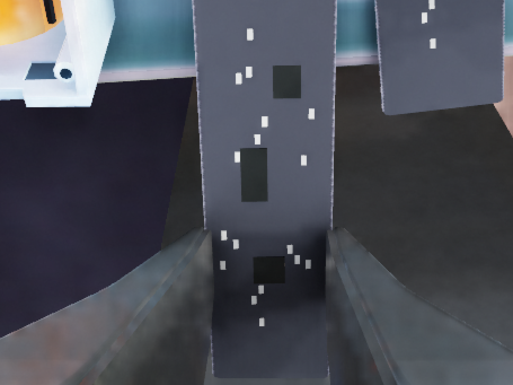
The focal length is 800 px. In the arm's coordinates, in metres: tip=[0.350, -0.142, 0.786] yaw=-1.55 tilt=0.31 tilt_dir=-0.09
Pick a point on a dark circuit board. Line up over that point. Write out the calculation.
Dark circuit board: at (425, 36)
Where the gripper would land: above the picture
Gap right in the picture ~ 0.026 m
Gap up in the picture ~ 0.031 m, after correcting for the viewing angle (in raw pixels, the point is below the landing spot)
Picture right, in the arm's axes = (cos(yaw), sin(yaw)) = (cos(-1.55), sin(-1.55)) = (0.021, -1.000)
Picture up, in the arm's axes = (-sin(yaw), cos(yaw)) = (1.000, 0.021)
Move = gap right * picture right + gap up * picture up = 0.026 * (0.021, -1.000) + 0.031 * (1.000, 0.021) = (0.032, -0.025) m
Target = tip + move = (0.350, -0.142) + (0.032, -0.025) = (0.382, -0.167) m
Length of the move = sqrt(0.032**2 + (-0.025)**2) = 0.041 m
Lined up to begin with (within 0.02 m)? 0.041 >= 0.02, so no
